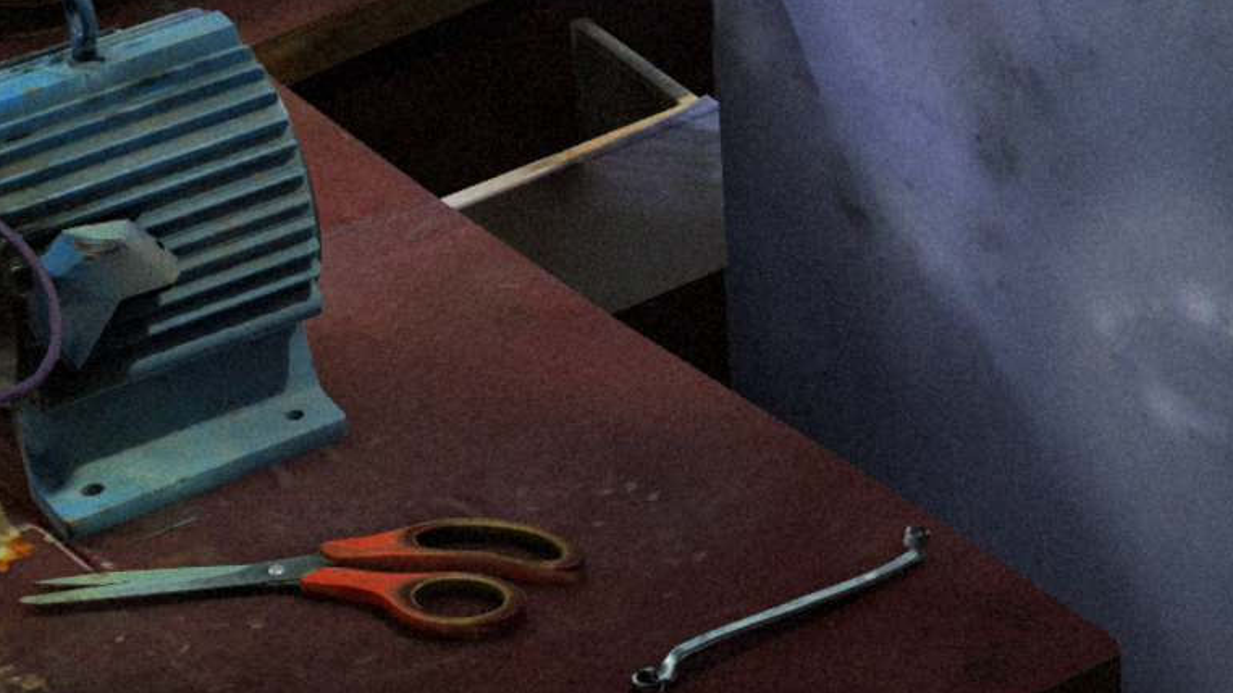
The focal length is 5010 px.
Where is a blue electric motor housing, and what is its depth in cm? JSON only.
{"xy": [157, 335], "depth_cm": 284.1}
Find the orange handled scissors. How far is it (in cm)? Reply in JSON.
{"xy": [357, 567], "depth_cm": 279.1}
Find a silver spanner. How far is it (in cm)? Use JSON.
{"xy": [648, 677], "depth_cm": 269.2}
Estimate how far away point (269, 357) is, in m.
2.916
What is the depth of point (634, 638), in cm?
273.0
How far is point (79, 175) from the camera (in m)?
2.799
